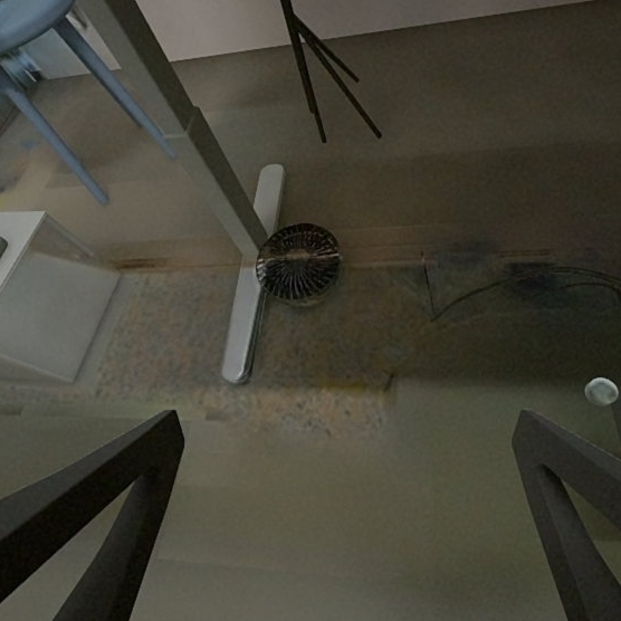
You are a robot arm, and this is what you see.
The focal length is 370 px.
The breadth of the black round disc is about 208 millimetres.
